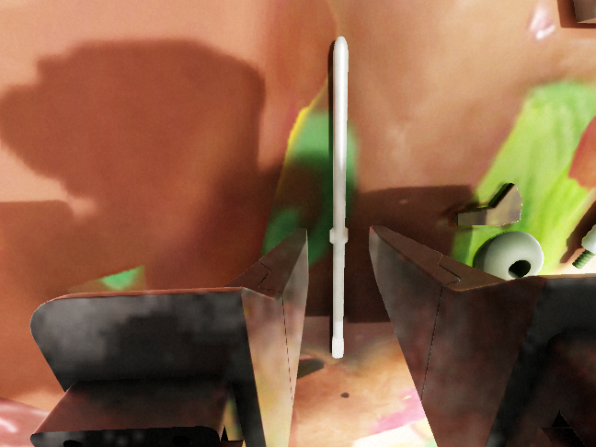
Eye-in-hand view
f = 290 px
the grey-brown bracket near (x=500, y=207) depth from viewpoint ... 10.5 centimeters.
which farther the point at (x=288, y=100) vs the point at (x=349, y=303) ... The point at (x=349, y=303).
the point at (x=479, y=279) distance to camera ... 6.1 centimeters.
